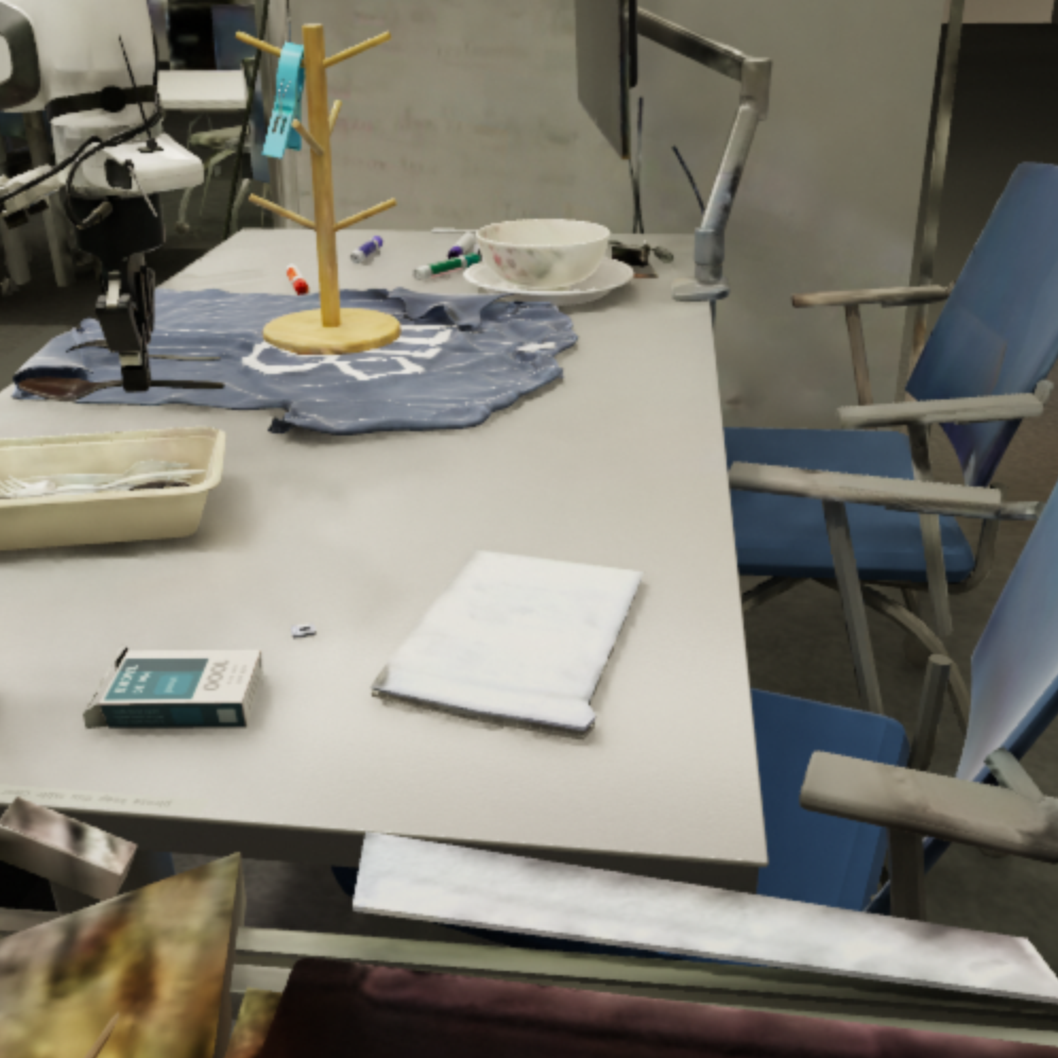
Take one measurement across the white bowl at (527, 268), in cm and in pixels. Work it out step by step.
Physical span ≈ 15.6 cm
Opposite edges: (482, 254), (602, 254)
Span in pixels = 602 - 482 = 120 px
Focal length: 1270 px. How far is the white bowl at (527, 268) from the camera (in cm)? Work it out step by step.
Depth = focal length * physical span / span in pixels = 1270 * 15.6 / 120 = 165.1 cm
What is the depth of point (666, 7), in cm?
241.6
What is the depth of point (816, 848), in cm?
109.8
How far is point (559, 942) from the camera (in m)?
1.030
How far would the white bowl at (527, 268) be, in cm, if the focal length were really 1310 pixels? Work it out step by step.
Depth = focal length * physical span / span in pixels = 1310 * 15.6 / 120 = 170.3 cm
